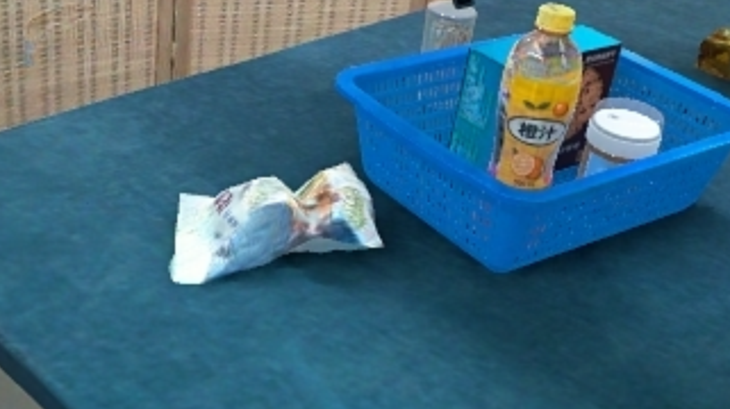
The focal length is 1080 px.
Input: Tell me whether the drink bottle at 546,82 is closer to the camera than the spot at pixel 53,405.
Output: No
Input: Tell me whether the basket at 505,239 is closer to the camera than the spot at pixel 62,62.
Output: Yes
Input: Tell me whether the spot at pixel 421,223 is closer to the camera than the spot at pixel 139,296.
Output: No
Input: Find the depth of the white snack bag at 342,223. (in inches) Digits only.
Output: 35.8
Input: Determine the distance from the spot at pixel 139,296 to the white snack bag at 342,223. (in inches) Digits only.
Output: 7.1
